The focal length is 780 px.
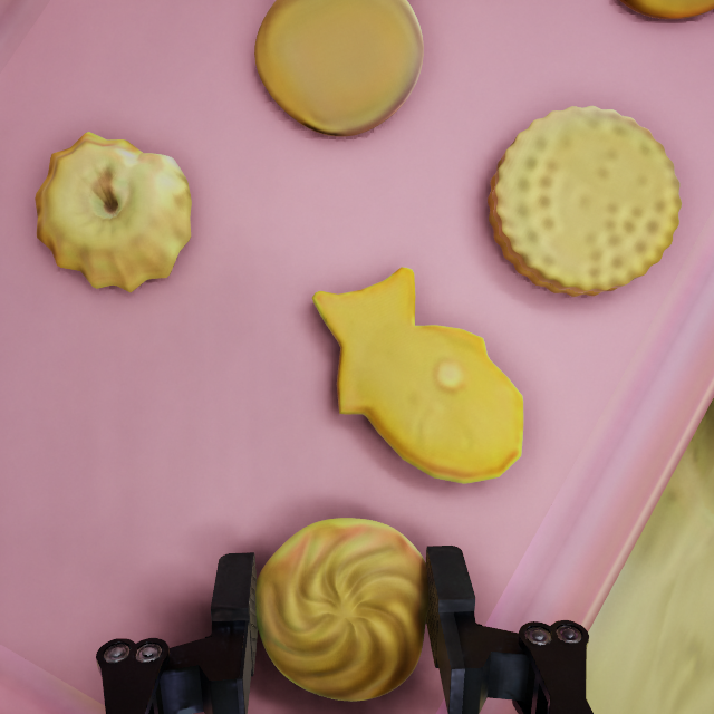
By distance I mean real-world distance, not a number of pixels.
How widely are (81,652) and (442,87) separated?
0.173m

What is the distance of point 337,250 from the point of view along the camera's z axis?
0.206 metres

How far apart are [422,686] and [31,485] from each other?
11.0 cm

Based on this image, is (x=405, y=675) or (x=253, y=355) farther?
(x=253, y=355)

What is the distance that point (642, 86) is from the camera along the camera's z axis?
0.704 ft

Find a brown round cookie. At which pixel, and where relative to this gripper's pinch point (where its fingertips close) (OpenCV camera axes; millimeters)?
[364, 50], offset (5, -131, 28)

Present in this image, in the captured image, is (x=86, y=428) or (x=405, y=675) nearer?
(x=405, y=675)

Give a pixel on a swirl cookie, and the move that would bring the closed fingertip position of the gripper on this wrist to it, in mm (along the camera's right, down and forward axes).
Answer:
[362, 580], offset (4, -5, -7)

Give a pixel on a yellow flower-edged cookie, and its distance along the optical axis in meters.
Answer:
[97, 209], 0.197 meters

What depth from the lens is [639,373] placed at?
207mm

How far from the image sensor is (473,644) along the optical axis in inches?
6.00

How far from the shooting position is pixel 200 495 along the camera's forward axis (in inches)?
7.82

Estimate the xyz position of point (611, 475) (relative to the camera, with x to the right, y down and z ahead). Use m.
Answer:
(0.065, 0.030, 0.199)

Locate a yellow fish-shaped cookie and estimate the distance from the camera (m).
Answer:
(431, 370), 0.191 m

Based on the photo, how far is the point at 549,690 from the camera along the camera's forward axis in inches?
5.44

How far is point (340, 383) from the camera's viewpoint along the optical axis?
19.4 cm

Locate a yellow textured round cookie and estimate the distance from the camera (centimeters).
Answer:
(597,222), 19.7 centimeters

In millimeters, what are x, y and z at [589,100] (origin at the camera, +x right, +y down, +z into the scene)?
(63, -70, 213)

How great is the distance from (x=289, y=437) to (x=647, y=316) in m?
0.100

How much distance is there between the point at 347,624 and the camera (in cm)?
16.7

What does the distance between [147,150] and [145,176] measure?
0.054 feet
